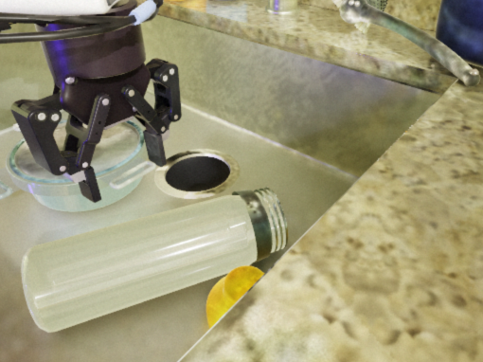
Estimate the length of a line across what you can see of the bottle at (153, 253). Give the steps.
Actual size ~ 6.5 cm
Opposite edges: (141, 218), (167, 293)
Apparent size = sqrt((167 - 141)**2 + (293 - 218)**2) = 79 px
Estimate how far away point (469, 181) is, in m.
0.232
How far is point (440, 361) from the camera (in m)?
0.143
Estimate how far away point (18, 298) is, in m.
0.337
